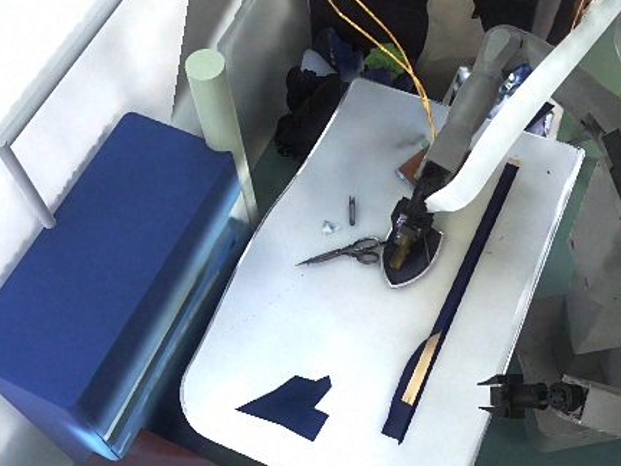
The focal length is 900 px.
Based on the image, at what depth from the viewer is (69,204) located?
2.490 metres

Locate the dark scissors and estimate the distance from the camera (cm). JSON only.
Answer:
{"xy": [312, 261], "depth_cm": 271.9}

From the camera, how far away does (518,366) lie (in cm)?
314.1

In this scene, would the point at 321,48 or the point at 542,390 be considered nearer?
the point at 542,390

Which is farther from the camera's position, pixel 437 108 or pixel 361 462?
pixel 437 108

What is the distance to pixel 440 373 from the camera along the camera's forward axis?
8.306 feet

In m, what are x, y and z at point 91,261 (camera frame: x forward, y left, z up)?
(2.399, 0.585, -0.075)

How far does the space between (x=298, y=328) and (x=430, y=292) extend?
40.5cm

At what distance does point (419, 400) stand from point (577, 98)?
0.919 meters

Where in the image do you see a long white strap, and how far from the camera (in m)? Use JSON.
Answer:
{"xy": [475, 173], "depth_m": 2.015}

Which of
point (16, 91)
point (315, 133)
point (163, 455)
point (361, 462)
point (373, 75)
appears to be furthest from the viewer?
point (315, 133)

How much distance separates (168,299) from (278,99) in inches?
62.00

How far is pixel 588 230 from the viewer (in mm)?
2305

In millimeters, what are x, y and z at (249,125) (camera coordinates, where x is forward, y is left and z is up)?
(3665, 250, 438)

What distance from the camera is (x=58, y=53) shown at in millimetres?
2291

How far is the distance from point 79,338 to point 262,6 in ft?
5.217

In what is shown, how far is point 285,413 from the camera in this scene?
2.501 m

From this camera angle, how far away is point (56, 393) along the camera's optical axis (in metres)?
2.223

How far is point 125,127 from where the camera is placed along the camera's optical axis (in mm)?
2609
